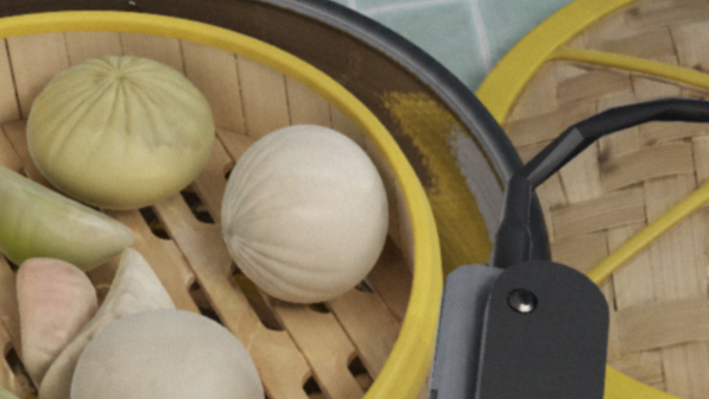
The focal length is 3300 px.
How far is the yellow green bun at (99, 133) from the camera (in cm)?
95.3
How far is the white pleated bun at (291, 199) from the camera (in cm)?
89.7
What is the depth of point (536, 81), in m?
1.011
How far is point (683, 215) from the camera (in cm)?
94.2
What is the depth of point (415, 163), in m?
0.960
